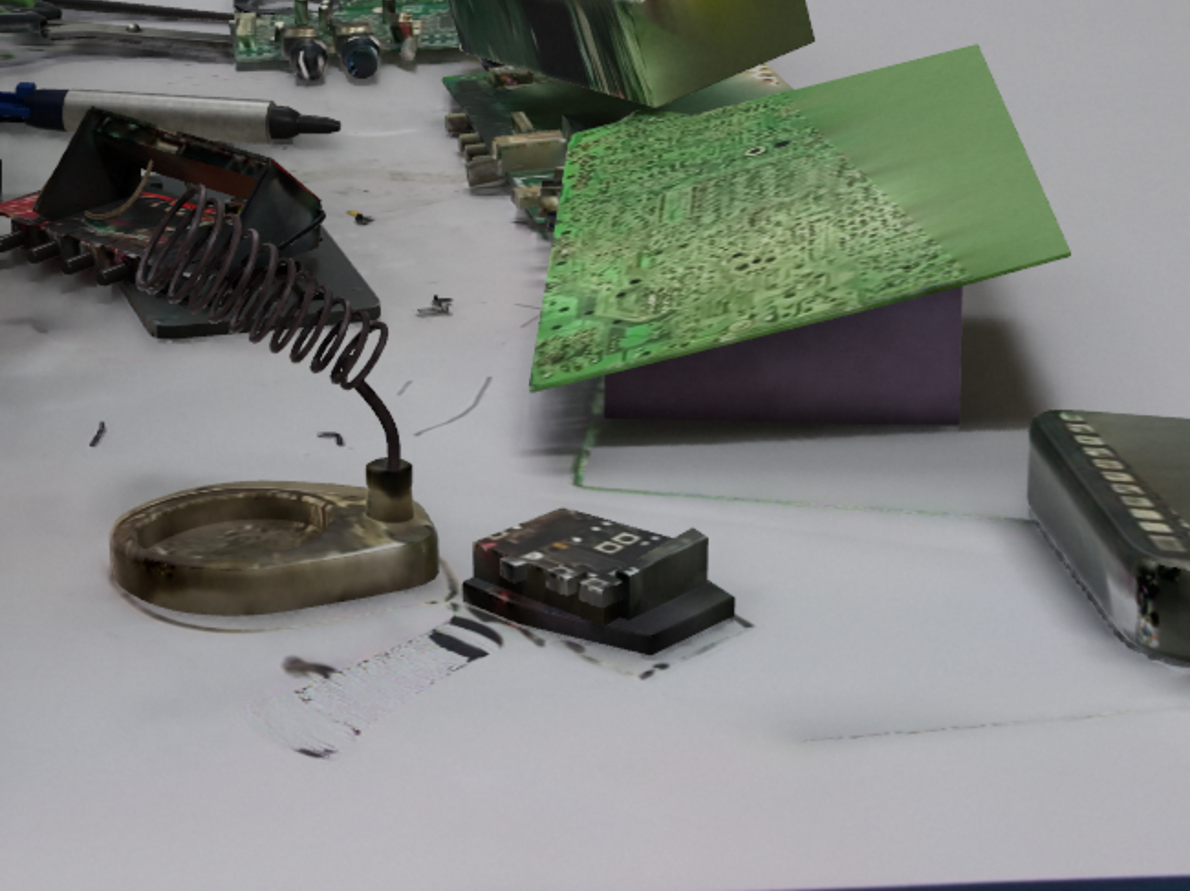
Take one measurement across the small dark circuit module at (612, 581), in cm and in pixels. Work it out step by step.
Physical span ~ 8.3 cm
Endpoints: (472, 560), (735, 601)
Span in pixels = sqrt((735 - 472)**2 + (601 - 560)**2) = 266 px
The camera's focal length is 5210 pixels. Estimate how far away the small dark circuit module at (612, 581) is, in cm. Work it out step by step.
Distance = focal length * physical span / span in pixels = 5210 * 8.3 / 266 = 162.6 cm
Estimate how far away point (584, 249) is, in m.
1.823
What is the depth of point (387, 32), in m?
2.166
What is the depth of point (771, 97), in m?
1.912
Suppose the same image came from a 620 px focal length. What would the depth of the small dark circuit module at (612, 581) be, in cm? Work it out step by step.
Distance = focal length * physical span / span in pixels = 620 * 8.3 / 266 = 19.3 cm
